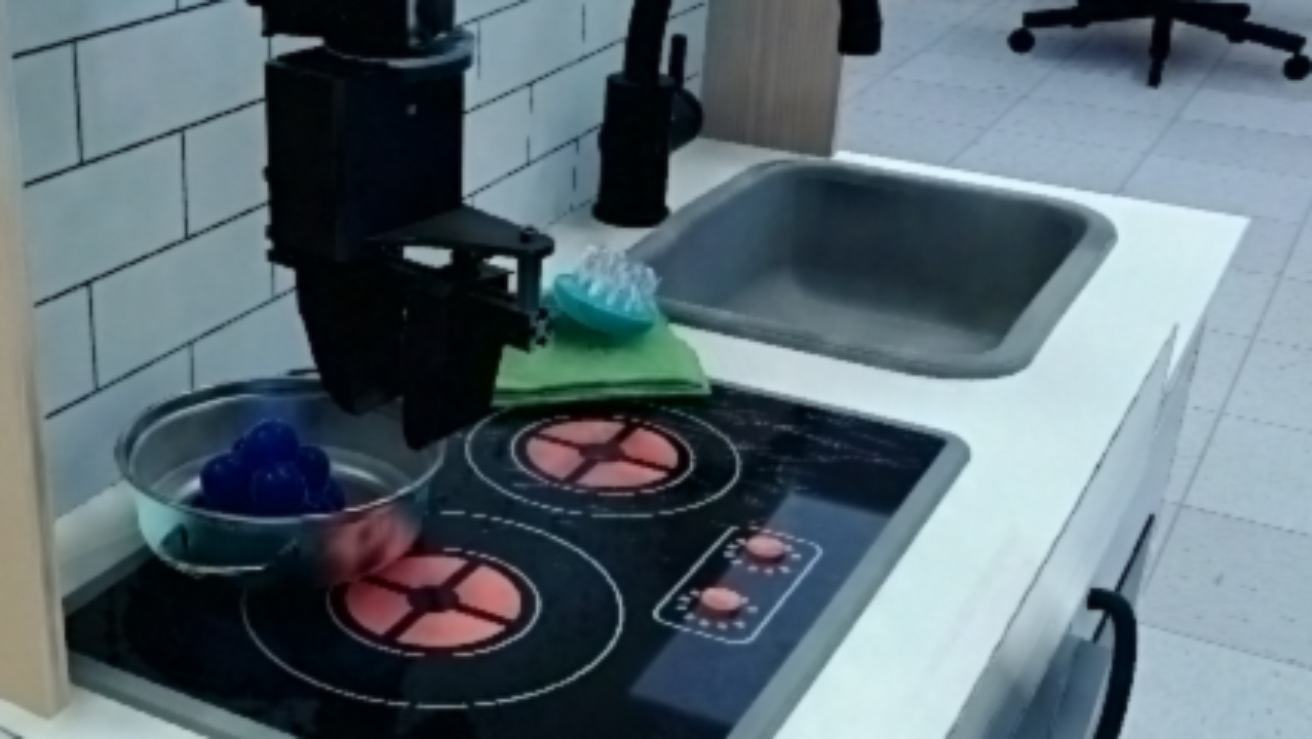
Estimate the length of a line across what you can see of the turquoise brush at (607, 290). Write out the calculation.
True span: about 3.7 cm
Opposite edges: (557, 274), (646, 303)
Span in pixels = sqrt((646 - 557)^2 + (303 - 274)^2) = 94 px
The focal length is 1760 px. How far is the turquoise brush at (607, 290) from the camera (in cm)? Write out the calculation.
Distance = focal length * true span / span in pixels = 1760 * 3.7 / 94 = 69.3 cm
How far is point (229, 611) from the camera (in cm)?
49.6
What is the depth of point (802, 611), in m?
0.501
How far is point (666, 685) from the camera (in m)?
0.466
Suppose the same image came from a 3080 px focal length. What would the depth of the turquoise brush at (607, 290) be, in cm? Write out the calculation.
Distance = focal length * true span / span in pixels = 3080 * 3.7 / 94 = 121.2 cm
